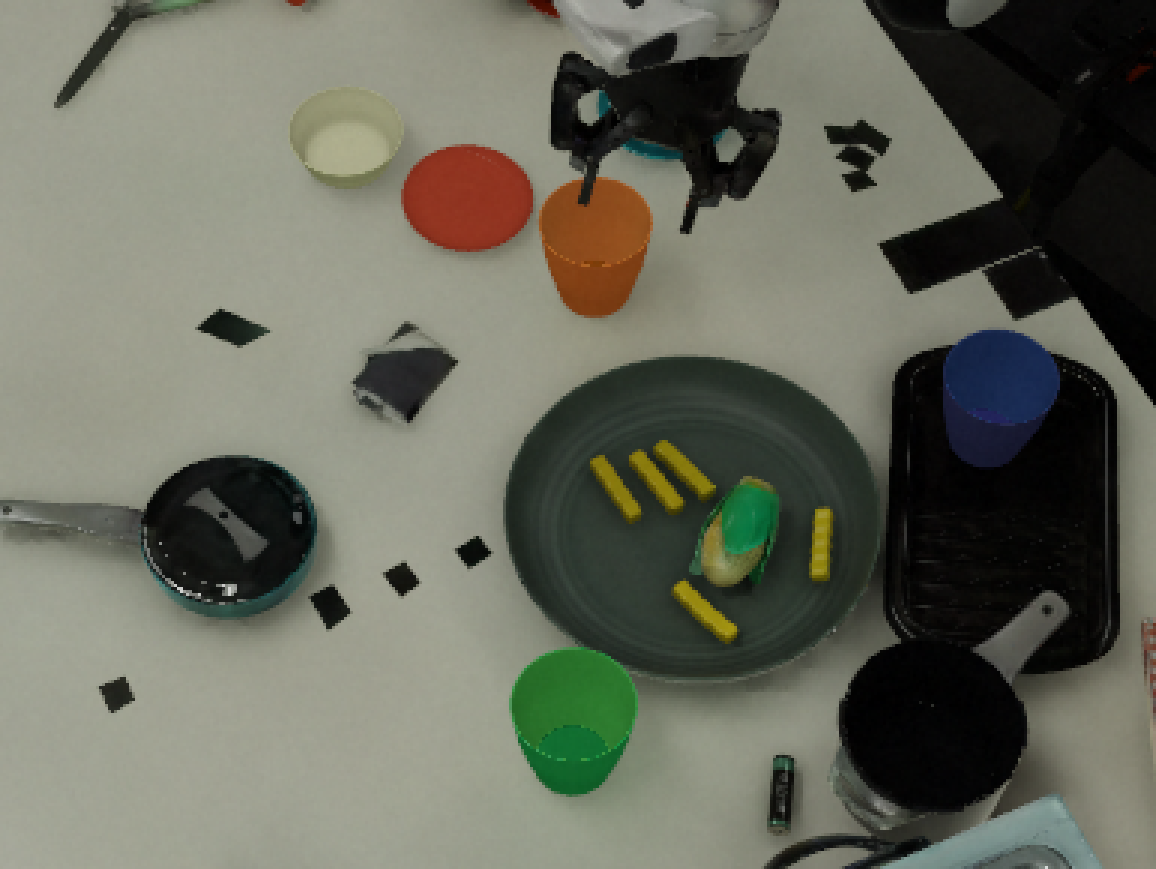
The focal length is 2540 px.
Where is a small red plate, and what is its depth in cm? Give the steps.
Location: (456, 187)
Edges: (402, 197), (533, 197)
Apparent size = 533 - 402 = 131 px
True size ~ 9.5 cm
Distance = focal length * true size / apparent size = 2540 * 9.5 / 131 = 184.2 cm
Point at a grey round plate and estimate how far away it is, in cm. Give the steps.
Location: (630, 585)
Edges: (503, 519), (882, 519)
Apparent size = 882 - 503 = 379 px
True size ~ 25.2 cm
Distance = focal length * true size / apparent size = 2540 * 25.2 / 379 = 168.9 cm
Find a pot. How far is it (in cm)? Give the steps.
Location: (908, 744)
Edges: (854, 677), (1026, 734)
Apparent size = sqrt((1026 - 854)**2 + (734 - 677)**2) = 181 px
True size ~ 11.2 cm
Distance = focal length * true size / apparent size = 2540 * 11.2 / 181 = 157.2 cm
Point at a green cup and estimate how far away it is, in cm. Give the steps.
Location: (561, 726)
Edges: (538, 778), (600, 653)
Apparent size = sqrt((600 - 538)**2 + (778 - 653)**2) = 140 px
True size ~ 8.7 cm
Distance = focal length * true size / apparent size = 2540 * 8.7 / 140 = 157.8 cm
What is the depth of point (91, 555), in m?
1.673
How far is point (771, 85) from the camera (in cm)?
192.1
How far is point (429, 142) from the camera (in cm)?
187.3
